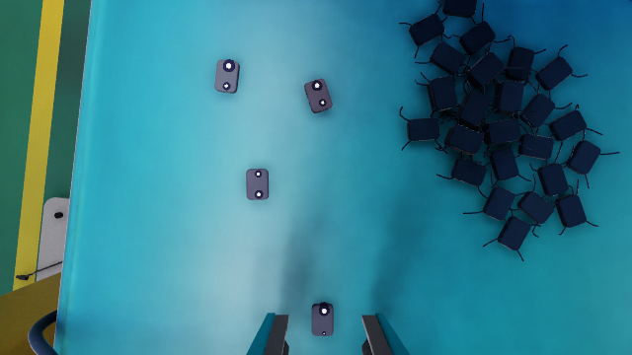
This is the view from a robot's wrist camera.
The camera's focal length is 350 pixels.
For the hand to aim right at the dark electronic component at (x=504, y=201), up or down according to its camera?
up

Tell me whether the dark electronic component at (x=504, y=201) is left or right of the end effector.
right

Straight-line distance, gripper fingertips to point (x=552, y=113)? No need to be exact.
19 centimetres

Which side would I find point (x=447, y=318) on relative to my fingers, left or right?
right

Compute the left/right, up/down and forward/back components of the move to point (x=479, y=180), in the hand frame. No need to be exact.
9 centimetres to the right, 8 centimetres up and 2 centimetres forward

Given the gripper's current pointing direction, how far ahead of the fingertips is point (x=447, y=318)? No need to be exact.
2 centimetres

Is 3.7 centimetres more than the distance from the fingertips to the small dark block at (x=321, y=329)? (yes/no)
yes

